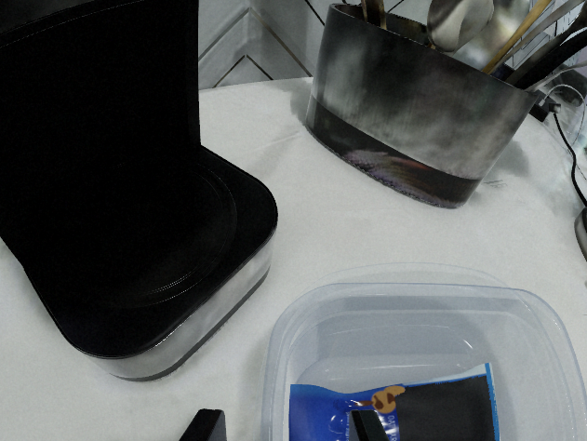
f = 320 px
### I want to know how far the large steel ladle seen at (562, 12) is from the camera. Report lengths in centimetres.
15.1 cm

### I want to know how far the steel utensil holder seen at (364, 93) is from the camera. Report lengths in centimetres.
24.8 cm

### I want to know how far the grey utensil seen at (463, 16) is from the camera. Report lengths in centimetres.
18.8 cm

### I want to know how far the wooden turner seen at (525, 25) is from the camera. Report lengths in centimetres.
18.7 cm

### I want to know how far the spot at (207, 131) is from the camera. Report lengths in centimetres.
30.9 cm

### I want to know how far the spot at (286, 193) is from the camera. Report lengths in centimetres.
26.2 cm

### Tell me the distance between the grey utensil seen at (463, 16) and the wooden turner seen at (525, 25). Report lengths in centimetres.
6.7 cm

